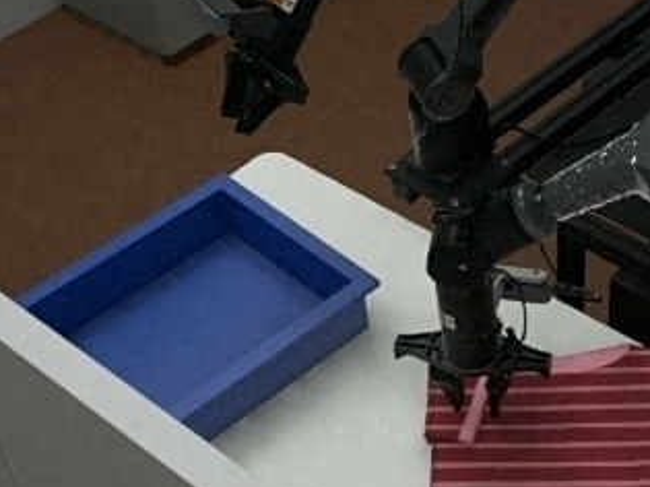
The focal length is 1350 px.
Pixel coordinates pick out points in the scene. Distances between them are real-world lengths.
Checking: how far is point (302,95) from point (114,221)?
around 1.59 metres
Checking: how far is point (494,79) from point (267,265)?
around 1.64 metres
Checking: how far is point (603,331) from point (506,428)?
around 0.18 metres
